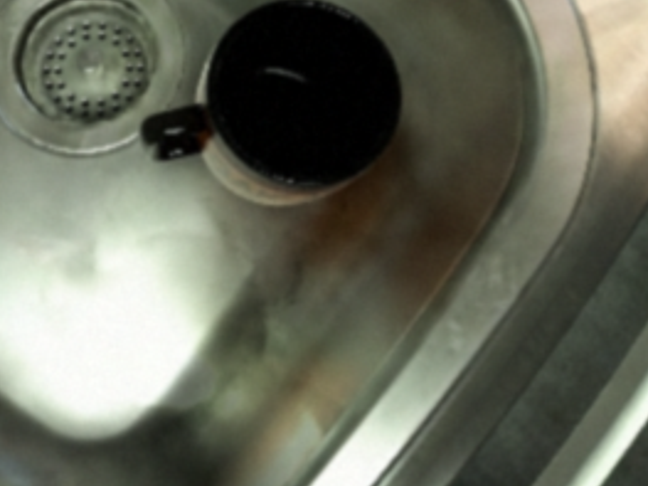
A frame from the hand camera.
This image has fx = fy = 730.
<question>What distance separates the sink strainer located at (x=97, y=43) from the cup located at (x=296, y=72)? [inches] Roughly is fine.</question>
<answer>about 5 inches</answer>
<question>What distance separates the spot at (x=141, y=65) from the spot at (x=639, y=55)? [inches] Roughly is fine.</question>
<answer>about 11 inches</answer>
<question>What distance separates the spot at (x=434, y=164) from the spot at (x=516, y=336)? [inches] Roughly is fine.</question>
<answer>about 5 inches</answer>
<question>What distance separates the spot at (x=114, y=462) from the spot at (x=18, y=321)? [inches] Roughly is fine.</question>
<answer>about 4 inches</answer>
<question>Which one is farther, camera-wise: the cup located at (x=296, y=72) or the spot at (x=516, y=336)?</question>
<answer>the cup located at (x=296, y=72)</answer>
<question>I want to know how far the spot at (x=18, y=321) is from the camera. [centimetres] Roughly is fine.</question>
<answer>about 39 centimetres</answer>
